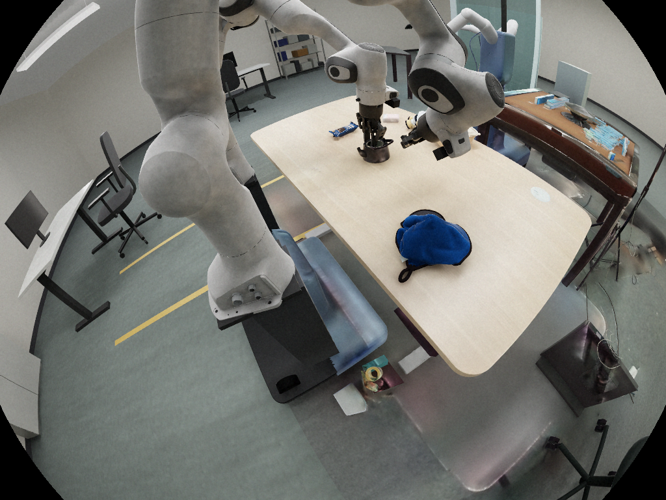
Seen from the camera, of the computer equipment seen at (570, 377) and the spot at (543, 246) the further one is the computer equipment seen at (570, 377).
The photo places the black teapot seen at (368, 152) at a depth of 77.7 centimeters.
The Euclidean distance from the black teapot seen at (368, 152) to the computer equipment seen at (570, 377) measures 137.1 centimeters.
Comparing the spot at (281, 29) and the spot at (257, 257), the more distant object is the spot at (281, 29).
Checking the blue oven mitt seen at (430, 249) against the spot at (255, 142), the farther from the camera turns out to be the spot at (255, 142).
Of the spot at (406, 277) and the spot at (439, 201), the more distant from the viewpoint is the spot at (439, 201).
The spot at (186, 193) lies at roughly 24.2 centimeters from the camera.
